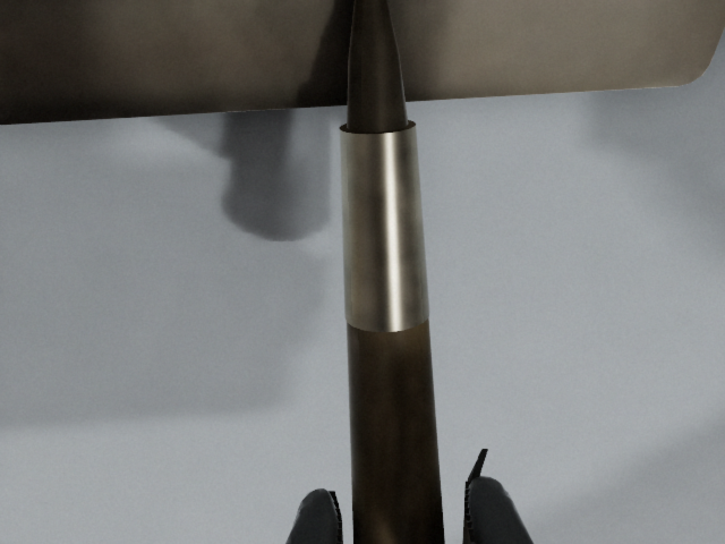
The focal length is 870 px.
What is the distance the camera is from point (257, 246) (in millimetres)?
138

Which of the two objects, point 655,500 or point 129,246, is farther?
point 655,500

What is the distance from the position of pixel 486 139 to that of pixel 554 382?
0.071 metres

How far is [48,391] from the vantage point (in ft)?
0.550

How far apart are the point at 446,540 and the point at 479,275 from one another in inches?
4.66

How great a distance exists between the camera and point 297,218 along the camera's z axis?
0.438ft

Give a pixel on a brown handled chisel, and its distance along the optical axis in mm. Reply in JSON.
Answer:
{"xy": [384, 451], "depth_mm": 92}

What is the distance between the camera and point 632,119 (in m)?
0.122

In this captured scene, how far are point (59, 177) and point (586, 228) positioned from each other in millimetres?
81

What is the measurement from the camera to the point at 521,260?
14.5 cm

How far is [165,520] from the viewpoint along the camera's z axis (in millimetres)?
218

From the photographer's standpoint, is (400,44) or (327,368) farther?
(327,368)

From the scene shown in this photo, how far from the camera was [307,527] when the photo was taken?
97 millimetres

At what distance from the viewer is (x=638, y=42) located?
0.294 ft

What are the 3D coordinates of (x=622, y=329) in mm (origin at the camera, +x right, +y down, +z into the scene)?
(49, 11, 163)

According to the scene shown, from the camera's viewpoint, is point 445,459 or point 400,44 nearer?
point 400,44

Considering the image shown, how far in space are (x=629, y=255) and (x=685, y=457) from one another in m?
0.085

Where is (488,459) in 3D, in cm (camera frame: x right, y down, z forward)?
(2.9, 4.4, 20.3)
